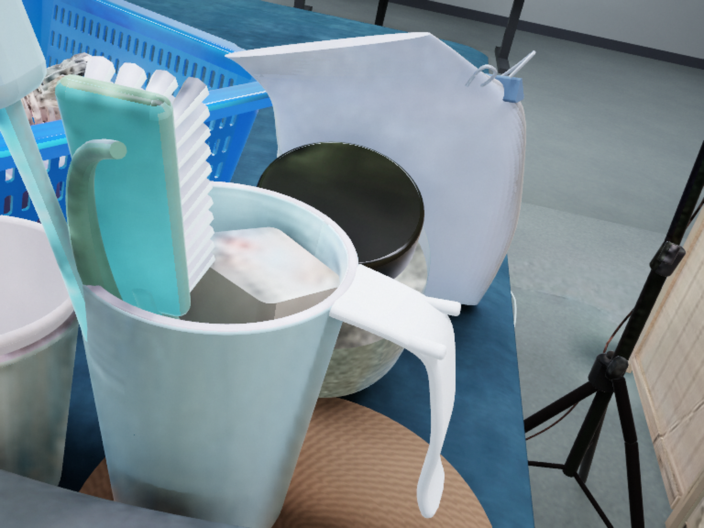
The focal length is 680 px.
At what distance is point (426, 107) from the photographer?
0.879 feet

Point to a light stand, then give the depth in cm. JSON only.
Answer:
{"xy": [612, 379], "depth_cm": 93.9}

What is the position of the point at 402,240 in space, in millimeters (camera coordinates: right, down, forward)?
(18, -8, 245)

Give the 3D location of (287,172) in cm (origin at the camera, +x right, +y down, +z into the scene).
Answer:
(-2.5, -3.5, 25.8)

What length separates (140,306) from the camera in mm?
187

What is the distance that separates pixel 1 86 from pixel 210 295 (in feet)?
0.299

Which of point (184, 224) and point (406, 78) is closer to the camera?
point (184, 224)

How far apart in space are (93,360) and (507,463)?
0.188m

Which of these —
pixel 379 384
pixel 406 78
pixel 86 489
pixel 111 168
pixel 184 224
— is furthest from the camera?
pixel 379 384

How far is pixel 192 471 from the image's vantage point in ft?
0.633

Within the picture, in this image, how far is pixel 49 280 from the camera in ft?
0.764

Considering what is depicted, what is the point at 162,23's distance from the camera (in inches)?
16.26

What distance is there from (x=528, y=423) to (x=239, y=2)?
2.502ft

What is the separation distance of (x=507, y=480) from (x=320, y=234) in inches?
5.70

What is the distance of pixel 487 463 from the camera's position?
294mm

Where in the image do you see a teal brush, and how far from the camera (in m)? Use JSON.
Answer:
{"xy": [82, 231], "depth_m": 0.153}

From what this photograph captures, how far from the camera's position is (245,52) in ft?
0.837

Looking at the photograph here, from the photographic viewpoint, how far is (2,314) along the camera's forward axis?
242 millimetres

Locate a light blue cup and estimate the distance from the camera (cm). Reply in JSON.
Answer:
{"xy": [243, 413], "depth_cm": 18.1}

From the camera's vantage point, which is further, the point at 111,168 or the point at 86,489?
the point at 86,489
